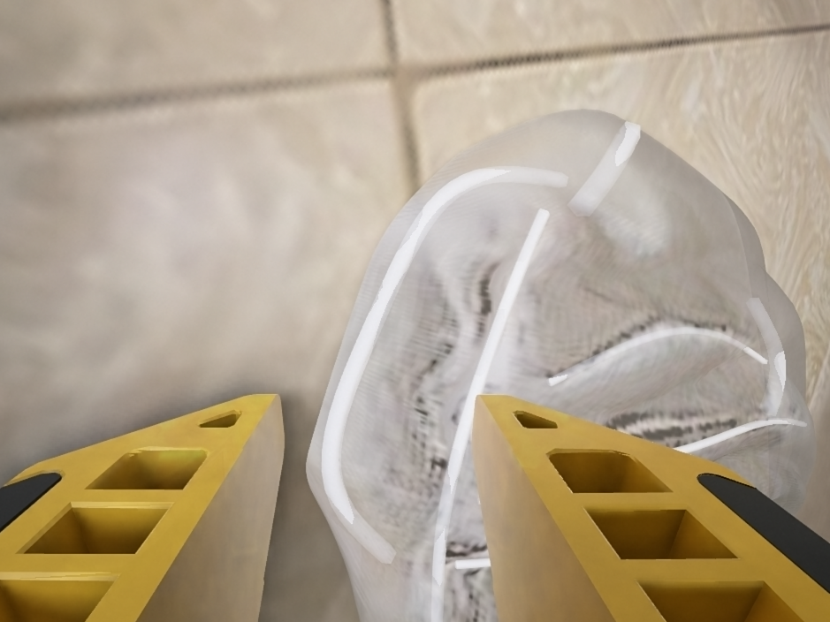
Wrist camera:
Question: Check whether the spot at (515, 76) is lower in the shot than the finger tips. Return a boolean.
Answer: False.

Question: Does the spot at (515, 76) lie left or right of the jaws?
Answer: Right.

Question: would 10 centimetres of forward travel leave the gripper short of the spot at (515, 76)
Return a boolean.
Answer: False

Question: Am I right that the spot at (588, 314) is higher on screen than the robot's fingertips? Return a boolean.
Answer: True.

